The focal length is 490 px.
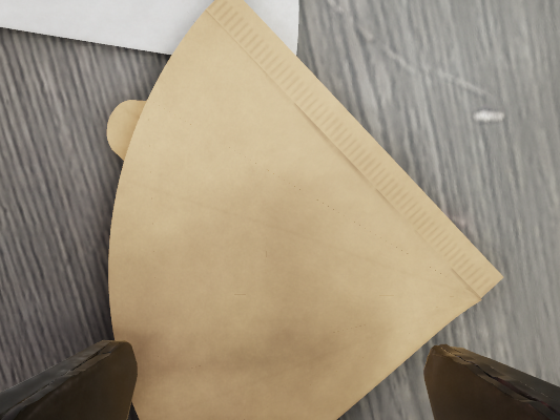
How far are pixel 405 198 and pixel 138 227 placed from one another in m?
0.079

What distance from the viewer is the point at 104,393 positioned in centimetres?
10.2

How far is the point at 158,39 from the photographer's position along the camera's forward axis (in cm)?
14.0

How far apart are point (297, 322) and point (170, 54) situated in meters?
0.088

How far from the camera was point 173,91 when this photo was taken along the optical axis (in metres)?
0.136

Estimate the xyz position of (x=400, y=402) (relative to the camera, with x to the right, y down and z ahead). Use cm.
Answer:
(3.9, 6.2, 15.8)

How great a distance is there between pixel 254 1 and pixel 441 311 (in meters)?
0.109

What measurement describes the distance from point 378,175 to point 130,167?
7.2 centimetres

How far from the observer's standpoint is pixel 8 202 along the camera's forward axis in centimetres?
14.4

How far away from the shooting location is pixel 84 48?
0.141 metres

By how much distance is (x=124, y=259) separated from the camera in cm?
13.9

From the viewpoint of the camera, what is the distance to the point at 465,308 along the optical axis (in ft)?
0.500

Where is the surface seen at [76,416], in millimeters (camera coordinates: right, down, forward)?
(-37, 38, 89)

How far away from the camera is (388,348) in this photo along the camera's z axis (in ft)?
0.500
